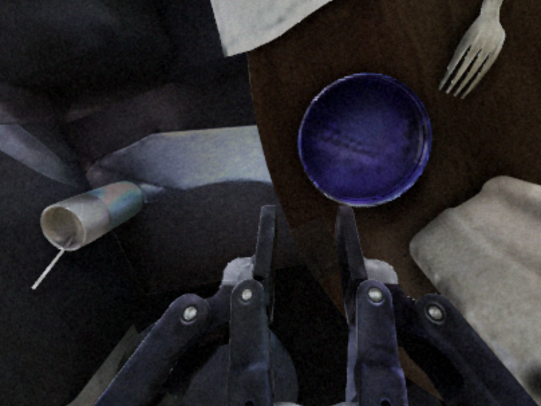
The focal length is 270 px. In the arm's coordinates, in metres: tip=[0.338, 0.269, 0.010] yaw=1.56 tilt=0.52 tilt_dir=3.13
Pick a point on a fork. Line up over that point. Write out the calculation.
Fork: pixel (476, 36)
Going straight down, the gripper lands at: (303, 181)
Gap right in the picture: about 0.111 m
Gap up in the picture: about 0.099 m
Picture right, in the arm's axes = (cos(yaw), sin(yaw)) = (cos(1.56), sin(1.56)) = (0.011, 1.000)
Picture up, in the arm's axes = (-sin(yaw), cos(yaw)) = (-1.000, 0.011)
Move = gap right * picture right + gap up * picture up = 0.111 * (0.011, 1.000) + 0.099 * (-1.000, 0.011) = (-0.098, 0.112) m
New position = tip + move = (0.338, 0.269) + (-0.098, 0.112) = (0.240, 0.381) m
Distance to move = sqrt((-0.098)^2 + 0.112^2) = 0.149 m
Lined up before moving (within 0.02 m)? 0.149 >= 0.02, so no
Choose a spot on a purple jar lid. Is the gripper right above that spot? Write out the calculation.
Purple jar lid: pixel (346, 152)
Going straight down, the gripper lands at: (303, 181)
Gap right in the picture: about 0.032 m
Gap up in the picture: about 0.023 m
Picture right, in the arm's axes = (cos(yaw), sin(yaw)) = (cos(1.56), sin(1.56)) = (0.011, 1.000)
Picture up, in the arm's axes = (-sin(yaw), cos(yaw)) = (-1.000, 0.011)
Move = gap right * picture right + gap up * picture up = 0.032 * (0.011, 1.000) + 0.023 * (-1.000, 0.011) = (-0.023, 0.032) m
New position = tip + move = (0.338, 0.269) + (-0.023, 0.032) = (0.315, 0.301) m
Distance to move = sqrt((-0.023)^2 + 0.032^2) = 0.039 m
Lined up (within 0.02 m)? 0.039 >= 0.02, so no
